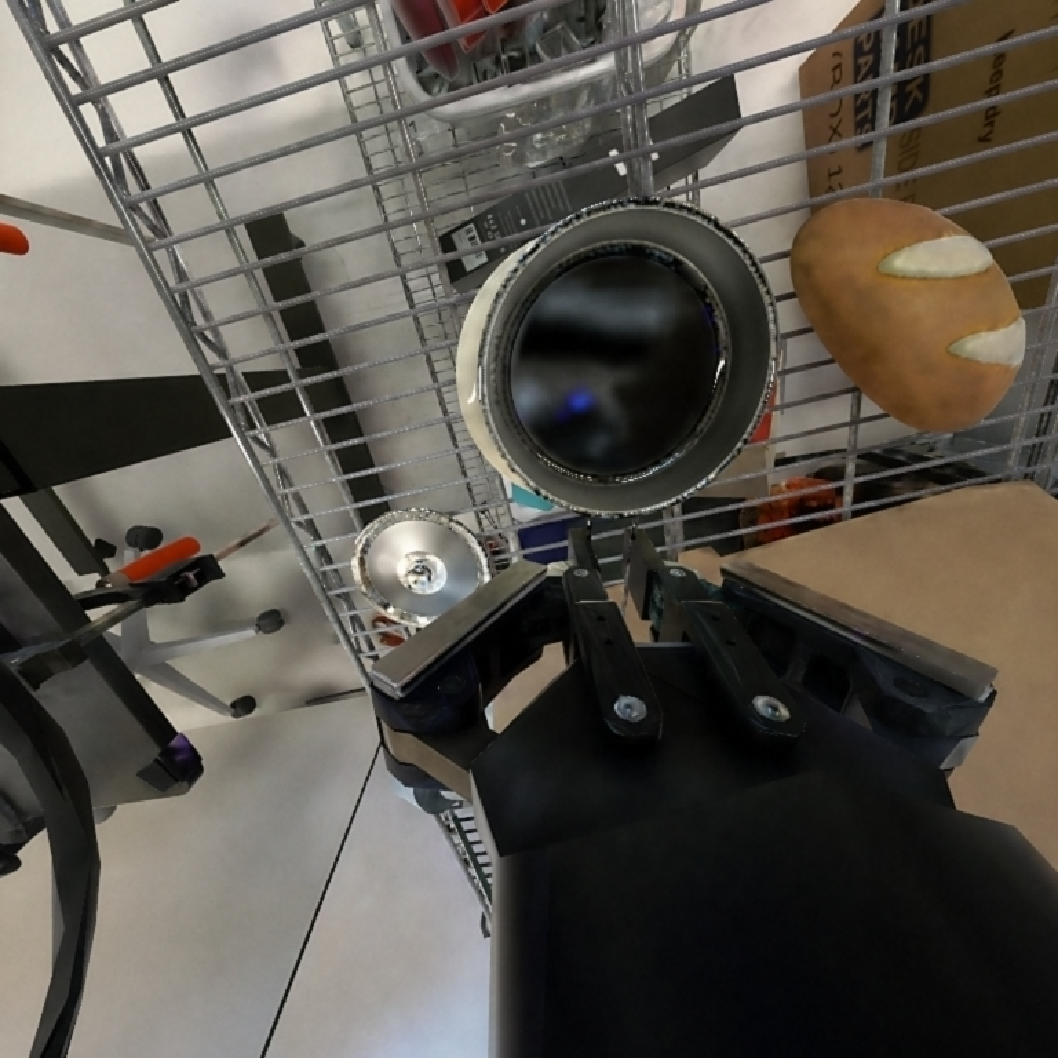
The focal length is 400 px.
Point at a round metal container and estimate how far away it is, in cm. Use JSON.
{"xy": [582, 364], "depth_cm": 15.3}
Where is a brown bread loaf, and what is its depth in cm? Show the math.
Pixel: (930, 347)
Edge pixels: (816, 212), (1002, 398)
Size in pixels = sqrt((1002 - 816)^2 + (398 - 212)^2) = 263 px
Physical size ≈ 12.7 cm
Depth = focal length * physical size / size in pixels = 400 * 12.7 / 263 = 19.3 cm
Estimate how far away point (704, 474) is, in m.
0.146
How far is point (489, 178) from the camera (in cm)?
76.2
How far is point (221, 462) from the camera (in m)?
0.971
